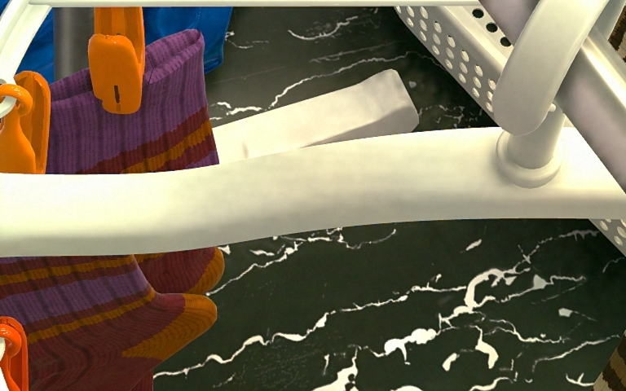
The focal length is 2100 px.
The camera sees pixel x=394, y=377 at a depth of 107.2cm.
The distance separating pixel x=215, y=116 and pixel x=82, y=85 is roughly 43.4cm.
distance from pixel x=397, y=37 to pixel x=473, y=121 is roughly 6.7cm
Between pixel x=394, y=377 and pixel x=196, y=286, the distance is 24.2cm.
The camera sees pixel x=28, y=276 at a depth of 73.9cm.
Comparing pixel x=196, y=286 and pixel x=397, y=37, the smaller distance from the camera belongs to pixel x=196, y=286.
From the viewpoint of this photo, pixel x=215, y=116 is 113.9cm away.
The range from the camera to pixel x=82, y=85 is 70.6cm.
